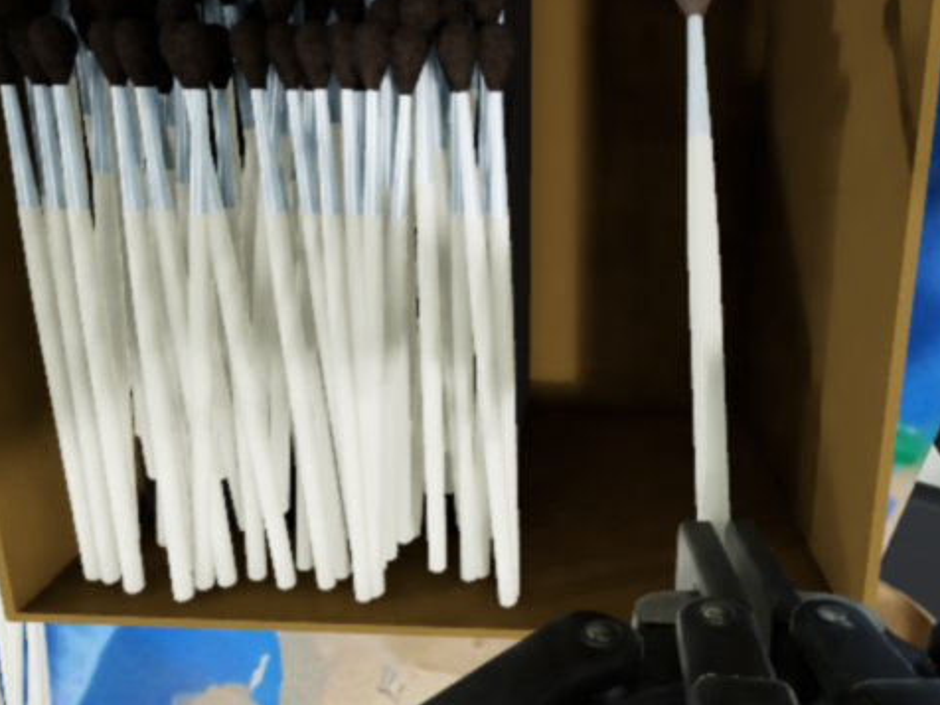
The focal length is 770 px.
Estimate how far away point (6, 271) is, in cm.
26.1
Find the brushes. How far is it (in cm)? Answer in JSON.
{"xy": [354, 40], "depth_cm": 22.8}
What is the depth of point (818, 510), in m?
0.306
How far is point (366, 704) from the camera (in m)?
0.531
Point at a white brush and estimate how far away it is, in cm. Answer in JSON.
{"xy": [700, 218], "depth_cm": 18.5}
